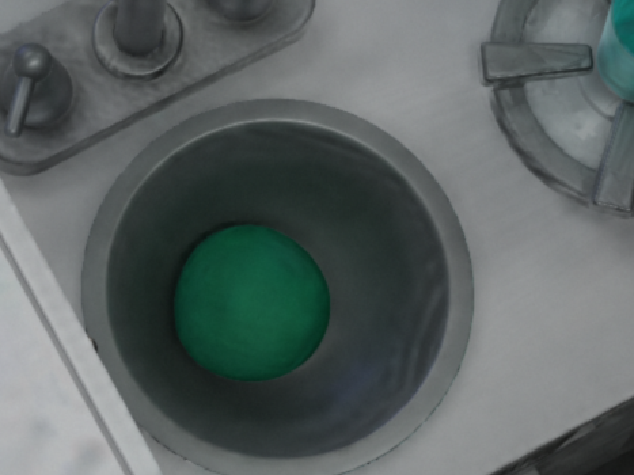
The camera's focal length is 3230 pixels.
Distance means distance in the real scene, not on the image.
how far between the spot at column 181, row 4 and the spot at column 92, row 204
I get 0.1 m.
how far between the spot at column 25, row 471 and the spot at column 439, row 97
I get 0.5 m.
how far between the spot at column 454, row 228 and the spot at column 274, row 394
I get 0.1 m.
